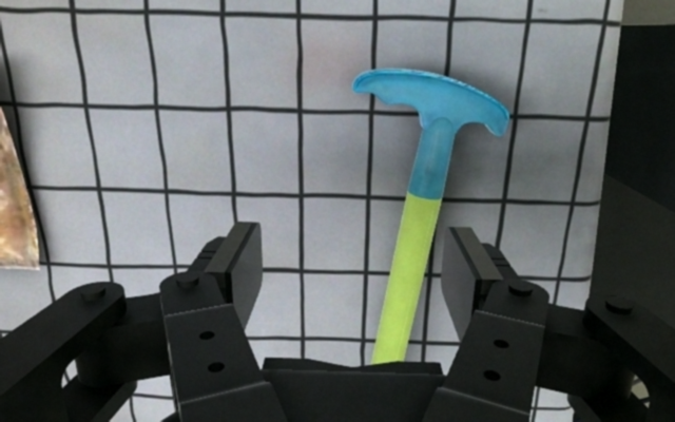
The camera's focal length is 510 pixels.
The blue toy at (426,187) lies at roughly 9.7 in from the camera.
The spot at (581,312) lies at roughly 4.4 in from the camera.
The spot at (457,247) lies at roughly 5.4 in from the camera.
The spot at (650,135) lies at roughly 17.0 in from the camera.
